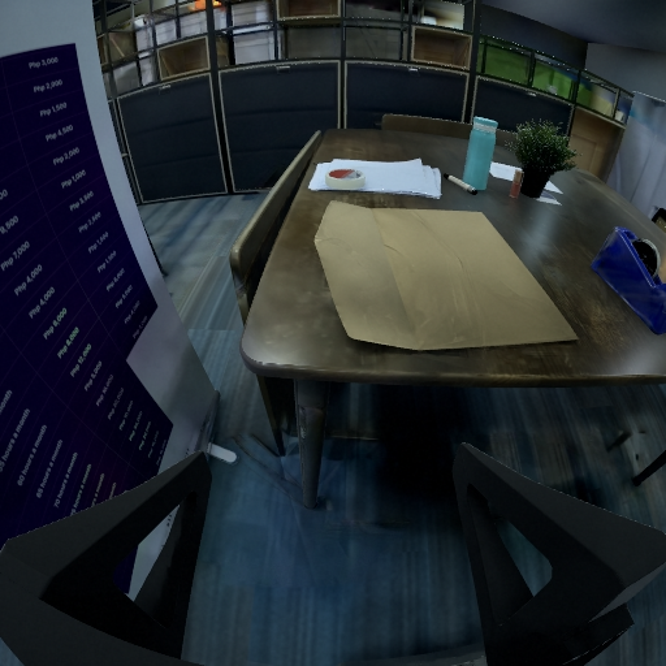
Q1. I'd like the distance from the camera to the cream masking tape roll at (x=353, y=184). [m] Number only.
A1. 0.688

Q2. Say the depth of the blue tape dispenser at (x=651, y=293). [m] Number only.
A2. 0.380

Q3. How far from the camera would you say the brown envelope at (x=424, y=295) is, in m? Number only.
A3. 0.431

